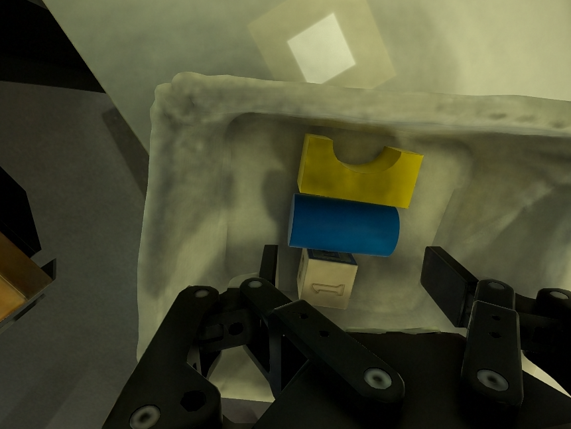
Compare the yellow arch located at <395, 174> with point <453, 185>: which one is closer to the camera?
The yellow arch located at <395, 174>.
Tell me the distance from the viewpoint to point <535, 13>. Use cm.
Approx. 17.9 cm.
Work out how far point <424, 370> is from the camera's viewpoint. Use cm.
Approx. 8.2 cm.
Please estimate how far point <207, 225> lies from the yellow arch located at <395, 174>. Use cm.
Approx. 10.6 cm.
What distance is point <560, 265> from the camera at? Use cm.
Approx. 13.2 cm.
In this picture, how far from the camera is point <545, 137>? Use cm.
Approx. 13.5 cm.
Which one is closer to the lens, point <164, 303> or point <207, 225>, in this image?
Point <164, 303>.
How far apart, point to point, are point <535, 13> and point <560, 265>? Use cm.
Approx. 14.4 cm.
